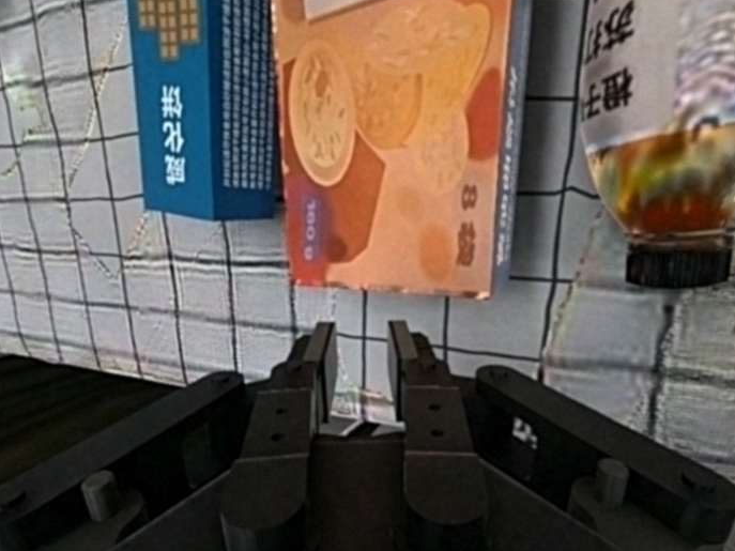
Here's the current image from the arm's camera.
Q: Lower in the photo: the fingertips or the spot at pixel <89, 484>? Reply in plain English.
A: The spot at pixel <89, 484> is lower in the photo.
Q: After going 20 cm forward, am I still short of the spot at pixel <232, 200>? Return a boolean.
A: False
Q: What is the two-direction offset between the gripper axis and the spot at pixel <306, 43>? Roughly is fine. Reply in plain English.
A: About 2 cm to the left and 11 cm up.
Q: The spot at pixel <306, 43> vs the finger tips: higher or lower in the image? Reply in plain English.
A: The spot at pixel <306, 43> is higher in the image.
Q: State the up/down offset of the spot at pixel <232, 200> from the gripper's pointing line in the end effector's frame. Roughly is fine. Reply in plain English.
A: Looks like 5 cm up.
